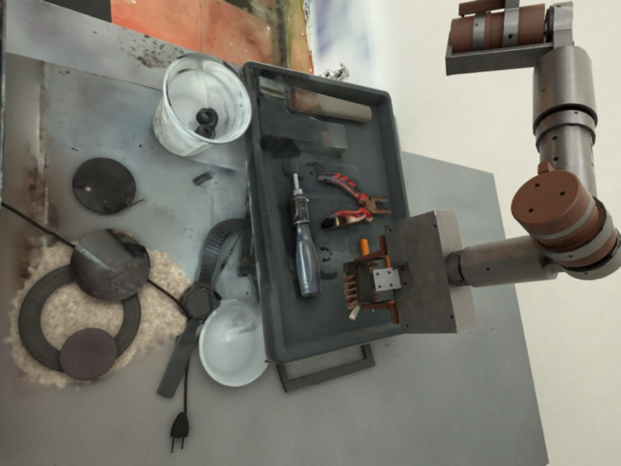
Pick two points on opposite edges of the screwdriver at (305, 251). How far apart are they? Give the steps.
Actual span ≈ 18.5 cm
Edges: (294, 173), (312, 296)
Apparent span = √((312 - 294)² + (296 - 173)²) = 124 px
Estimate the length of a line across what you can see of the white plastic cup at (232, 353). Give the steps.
Actual span ≈ 11.0 cm
Edges: (225, 303), (237, 386)
Apparent span = √((237 - 225)² + (386 - 303)²) = 84 px
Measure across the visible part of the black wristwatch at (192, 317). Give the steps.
Actual span ≈ 25.3 cm
Edges: (162, 396), (232, 218)
Apparent span = √((232 - 162)² + (396 - 218)²) = 191 px
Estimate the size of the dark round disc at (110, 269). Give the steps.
Actual span ≈ 8.9 cm
Edges: (110, 228), (110, 300)
Apparent span = 300 - 228 = 72 px
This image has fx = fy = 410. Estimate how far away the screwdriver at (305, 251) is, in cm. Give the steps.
Depth = focal length · actual span / apparent span = 410 · 18.5 / 124 = 61.2 cm
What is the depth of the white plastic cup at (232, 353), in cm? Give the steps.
Depth = focal length · actual span / apparent span = 410 · 11.0 / 84 = 53.7 cm
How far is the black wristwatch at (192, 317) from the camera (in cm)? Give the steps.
Depth = focal length · actual span / apparent span = 410 · 25.3 / 191 = 54.3 cm
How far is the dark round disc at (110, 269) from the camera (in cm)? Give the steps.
Depth = focal length · actual span / apparent span = 410 · 8.9 / 72 = 50.7 cm
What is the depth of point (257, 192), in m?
0.556
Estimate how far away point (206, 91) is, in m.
0.571
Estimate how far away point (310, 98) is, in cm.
65.5
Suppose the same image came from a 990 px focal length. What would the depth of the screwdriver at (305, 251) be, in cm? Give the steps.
Depth = focal length · actual span / apparent span = 990 · 18.5 / 124 = 147.7 cm
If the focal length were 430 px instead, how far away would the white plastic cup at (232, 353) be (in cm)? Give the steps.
Depth = focal length · actual span / apparent span = 430 · 11.0 / 84 = 56.3 cm
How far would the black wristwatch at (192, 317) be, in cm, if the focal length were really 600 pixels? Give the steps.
Depth = focal length · actual span / apparent span = 600 · 25.3 / 191 = 79.5 cm
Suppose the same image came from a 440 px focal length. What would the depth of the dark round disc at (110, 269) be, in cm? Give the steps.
Depth = focal length · actual span / apparent span = 440 · 8.9 / 72 = 54.4 cm
